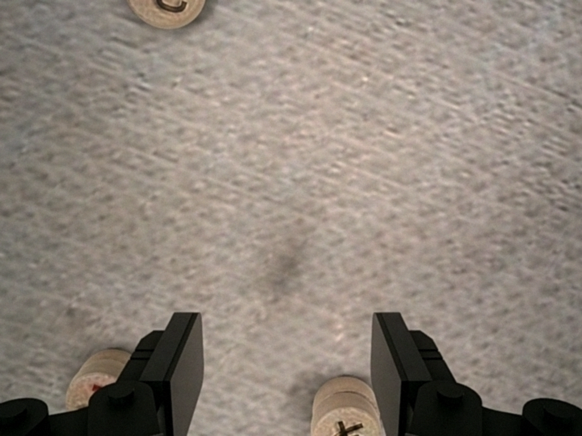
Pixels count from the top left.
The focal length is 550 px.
Is the point at x=98, y=423 further back in the scene than the point at x=365, y=402?
No
Distance from camera to the point at x=191, y=356: does it exceed 200 mm?
No
If you stretched a string from the point at x=356, y=385 straight to the point at x=336, y=406, how long would it be in mm? Tell me briefly.
Just about 15 mm.
The point at x=112, y=398 and the point at x=336, y=406: which of them is farther from the lens? Answer in a sentence.
That would be the point at x=336, y=406.
Length of the straight line joining the point at x=112, y=398 and the point at x=98, y=423 in mm? Tell me briefly.
Approximately 6 mm.
So is the point at x=356, y=385 further from the camera than 400 mm, would you say?
No
